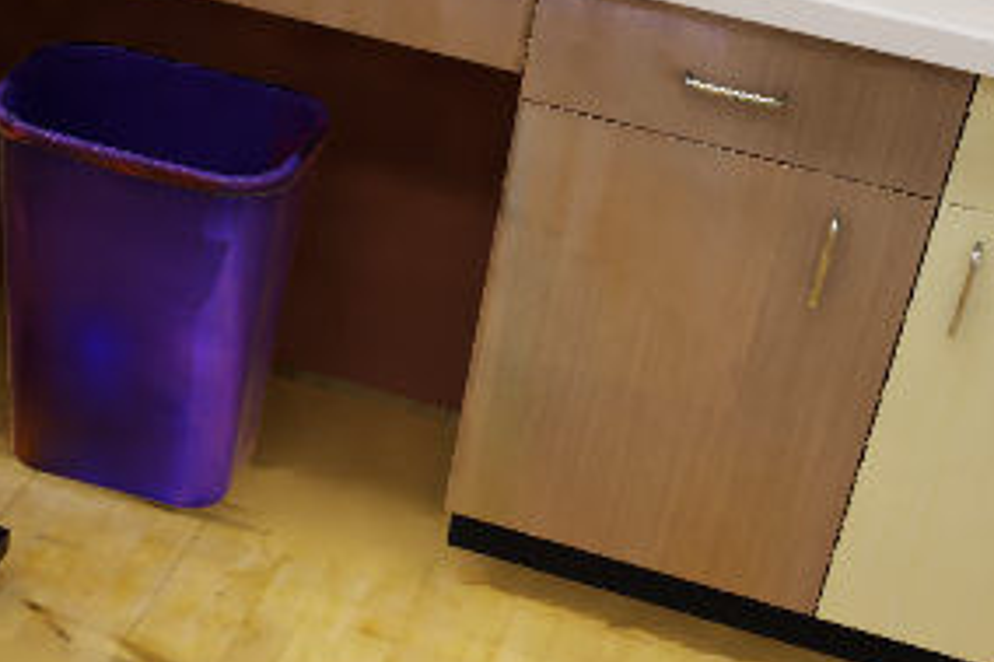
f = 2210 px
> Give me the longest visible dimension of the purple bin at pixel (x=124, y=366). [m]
Approx. 0.55 metres
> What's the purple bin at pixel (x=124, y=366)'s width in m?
Approx. 0.36 metres
